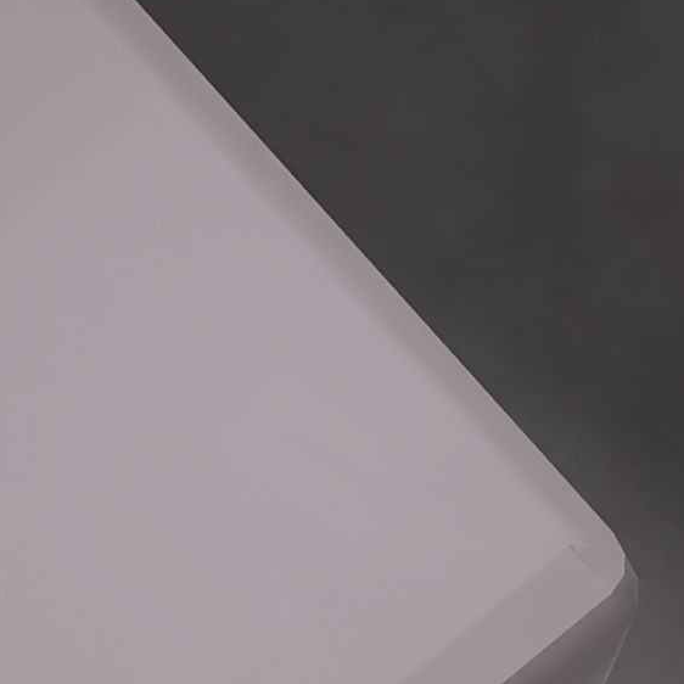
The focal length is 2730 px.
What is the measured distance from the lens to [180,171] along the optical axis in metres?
0.48

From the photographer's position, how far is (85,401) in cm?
44.9

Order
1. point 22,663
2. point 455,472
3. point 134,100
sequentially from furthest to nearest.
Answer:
point 134,100
point 455,472
point 22,663

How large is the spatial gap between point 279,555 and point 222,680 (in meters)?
0.02

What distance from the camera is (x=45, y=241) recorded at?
0.47 m

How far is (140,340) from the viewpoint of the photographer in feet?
1.50

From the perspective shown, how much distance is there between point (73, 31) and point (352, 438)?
0.10m

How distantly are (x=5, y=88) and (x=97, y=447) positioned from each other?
0.07 metres

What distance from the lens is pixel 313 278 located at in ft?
1.53

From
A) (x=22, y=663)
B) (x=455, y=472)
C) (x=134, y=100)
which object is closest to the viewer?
(x=22, y=663)

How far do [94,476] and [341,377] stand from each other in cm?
4.6

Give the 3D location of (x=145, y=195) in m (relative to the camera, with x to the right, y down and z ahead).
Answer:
(-0.034, -0.025, 0.473)

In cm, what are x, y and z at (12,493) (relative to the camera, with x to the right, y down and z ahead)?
(-5.3, 2.4, 43.8)

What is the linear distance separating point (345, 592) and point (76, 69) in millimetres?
112

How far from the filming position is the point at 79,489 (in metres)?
0.44

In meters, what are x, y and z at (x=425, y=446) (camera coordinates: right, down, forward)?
(0.014, 0.017, 0.452)

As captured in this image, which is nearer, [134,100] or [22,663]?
[22,663]

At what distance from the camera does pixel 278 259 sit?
0.47 metres

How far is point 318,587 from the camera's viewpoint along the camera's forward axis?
0.43m

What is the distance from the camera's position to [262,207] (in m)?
0.47

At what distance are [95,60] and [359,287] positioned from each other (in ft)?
0.21

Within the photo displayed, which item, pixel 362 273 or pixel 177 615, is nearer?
pixel 177 615

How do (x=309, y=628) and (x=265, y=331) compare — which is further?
(x=265, y=331)
